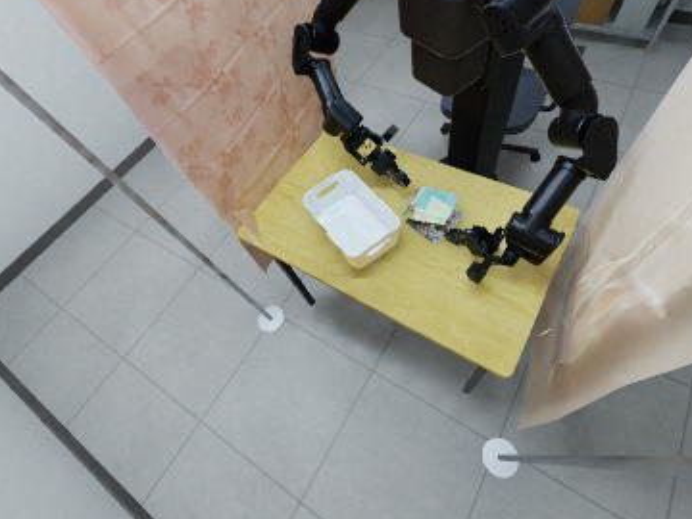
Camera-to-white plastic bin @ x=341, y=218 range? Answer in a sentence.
Looking through the camera, the white plastic bin @ x=341, y=218 is about 1.25 m away.
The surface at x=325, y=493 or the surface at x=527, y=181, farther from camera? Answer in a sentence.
Between the surface at x=325, y=493 and the surface at x=527, y=181, the one lying at greater depth is the surface at x=527, y=181.
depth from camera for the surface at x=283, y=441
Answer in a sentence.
Measured from the camera, the surface at x=283, y=441 is 1.66 m away.
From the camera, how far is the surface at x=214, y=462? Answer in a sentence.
Seen from the camera, the surface at x=214, y=462 lies at a depth of 1.67 m.
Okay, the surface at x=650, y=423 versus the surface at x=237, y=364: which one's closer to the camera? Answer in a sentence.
Of the surface at x=650, y=423 and the surface at x=237, y=364, nearest the camera position is the surface at x=650, y=423.
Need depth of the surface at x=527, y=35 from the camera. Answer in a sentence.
The camera's distance to the surface at x=527, y=35 comes out to 0.68 m.
